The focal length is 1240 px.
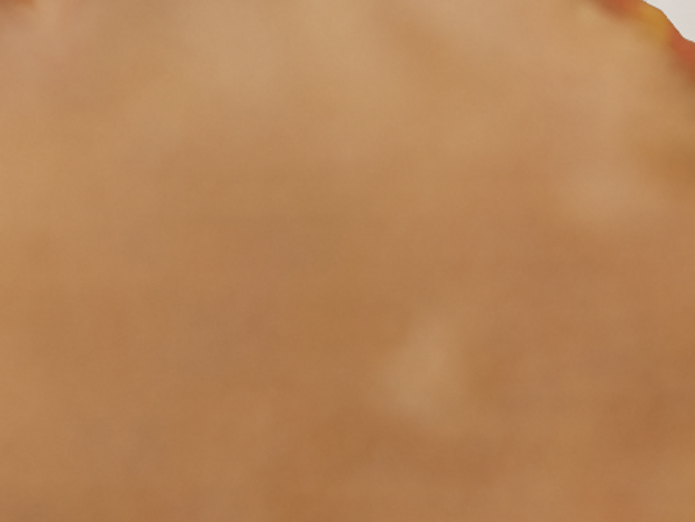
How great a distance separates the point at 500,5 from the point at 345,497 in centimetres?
4.4

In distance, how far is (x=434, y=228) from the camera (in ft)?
0.333

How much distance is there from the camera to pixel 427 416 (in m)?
0.106

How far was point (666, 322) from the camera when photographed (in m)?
0.102

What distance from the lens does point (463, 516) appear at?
109mm

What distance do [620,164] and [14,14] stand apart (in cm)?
4.9

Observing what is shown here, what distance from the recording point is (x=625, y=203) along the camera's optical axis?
10.0cm

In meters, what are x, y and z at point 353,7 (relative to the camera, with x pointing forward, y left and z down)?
(0.097, -0.001, -0.020)

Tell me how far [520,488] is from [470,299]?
0.059 ft

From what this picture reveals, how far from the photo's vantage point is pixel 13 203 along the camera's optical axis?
103 millimetres

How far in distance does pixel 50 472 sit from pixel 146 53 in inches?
1.48

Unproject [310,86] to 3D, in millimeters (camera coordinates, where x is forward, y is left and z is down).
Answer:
(99, 3, -14)

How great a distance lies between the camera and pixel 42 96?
0.329ft

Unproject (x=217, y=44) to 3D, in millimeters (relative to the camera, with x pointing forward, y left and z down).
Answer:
(98, 10, -17)

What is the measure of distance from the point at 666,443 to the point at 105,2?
0.059m

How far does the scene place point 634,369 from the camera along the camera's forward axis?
0.340ft

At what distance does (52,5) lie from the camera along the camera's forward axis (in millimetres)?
98
